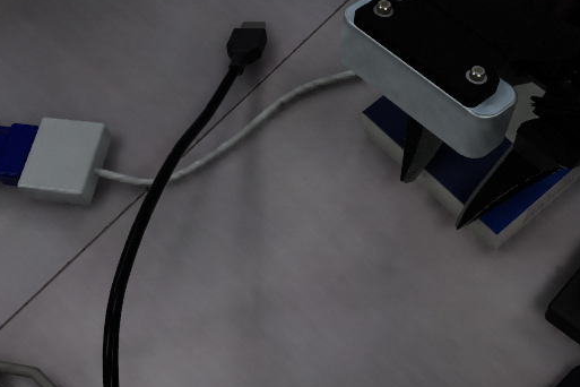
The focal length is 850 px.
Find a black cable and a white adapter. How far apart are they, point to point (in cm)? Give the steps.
Black cable: at (254, 40), depth ~ 48.7 cm
White adapter: at (42, 154), depth ~ 46.9 cm
Offset across the image ~ 13.5 cm
Depth offset = 48.7 - 46.9 = 1.8 cm
Straight-line distance = sqrt(offset across the image**2 + depth offset**2) = sqrt(13.5**2 + 1.8**2) = 13.6 cm
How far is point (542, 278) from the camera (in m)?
0.417
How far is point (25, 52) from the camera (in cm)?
52.4
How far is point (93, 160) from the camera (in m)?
0.465
